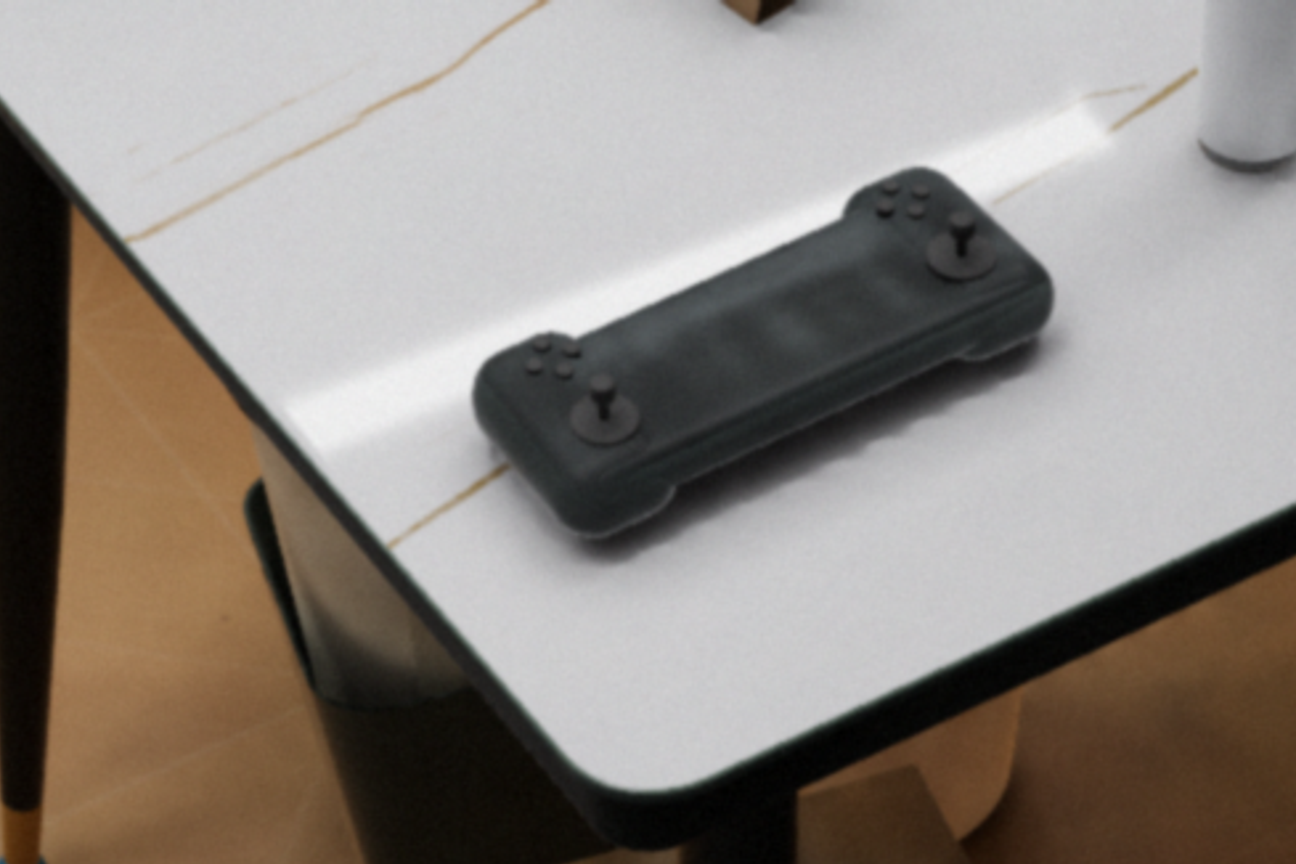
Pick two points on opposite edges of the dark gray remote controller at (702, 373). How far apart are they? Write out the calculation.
Real size ≈ 20.9 cm
Edges: (509, 463), (1007, 231)
Size in the image = √((1007 - 509)² + (463 - 231)²) = 549 px
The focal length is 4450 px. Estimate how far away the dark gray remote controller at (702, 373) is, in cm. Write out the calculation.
Distance from the camera = focal length · real size / size in the image = 4450 · 20.9 / 549 = 169.4 cm
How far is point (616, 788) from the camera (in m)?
1.508
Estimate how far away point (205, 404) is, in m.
2.818
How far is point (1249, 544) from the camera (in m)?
1.602
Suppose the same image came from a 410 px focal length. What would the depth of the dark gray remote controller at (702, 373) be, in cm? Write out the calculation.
Distance from the camera = focal length · real size / size in the image = 410 · 20.9 / 549 = 15.6 cm
